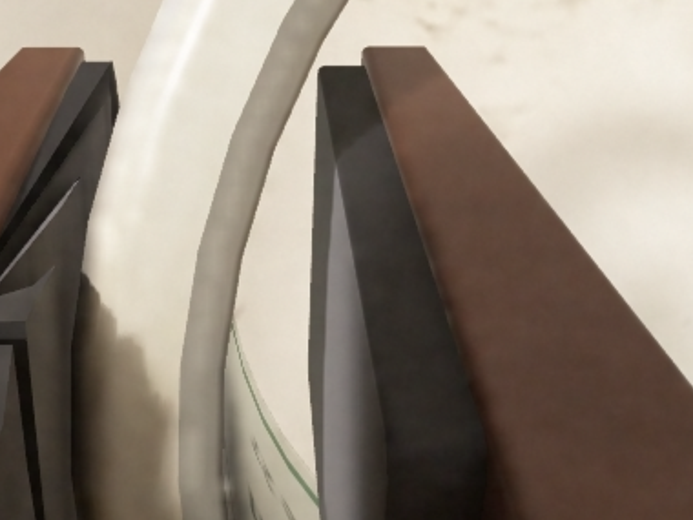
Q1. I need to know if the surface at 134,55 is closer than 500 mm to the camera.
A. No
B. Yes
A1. B

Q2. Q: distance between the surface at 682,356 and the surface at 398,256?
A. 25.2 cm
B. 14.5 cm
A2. A

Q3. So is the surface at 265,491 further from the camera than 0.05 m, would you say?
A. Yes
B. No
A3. A

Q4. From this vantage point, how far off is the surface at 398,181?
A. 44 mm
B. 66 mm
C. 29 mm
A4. A

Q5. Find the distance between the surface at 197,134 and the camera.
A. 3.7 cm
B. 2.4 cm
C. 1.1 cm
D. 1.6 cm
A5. A

